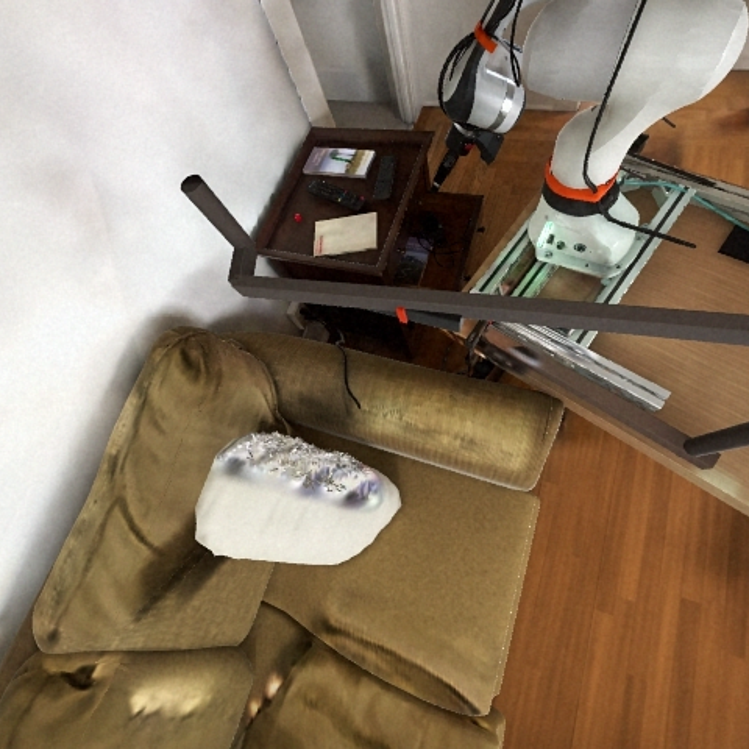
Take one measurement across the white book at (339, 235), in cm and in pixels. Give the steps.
Physical span ≈ 18.6 cm
Opposite edges: (315, 239), (377, 230)
Span in pixels = √((377 − 315)² + (239 − 230)²) = 63 px
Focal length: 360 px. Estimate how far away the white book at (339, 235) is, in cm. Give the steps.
Distance = focal length × physical span ÷ span in pixels = 360 × 18.6 ÷ 63 = 106.3 cm
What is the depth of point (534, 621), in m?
1.178
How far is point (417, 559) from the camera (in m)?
0.842
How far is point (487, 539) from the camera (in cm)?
82.6
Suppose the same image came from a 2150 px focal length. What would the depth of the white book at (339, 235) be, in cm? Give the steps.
Distance = focal length × physical span ÷ span in pixels = 2150 × 18.6 ÷ 63 = 634.8 cm
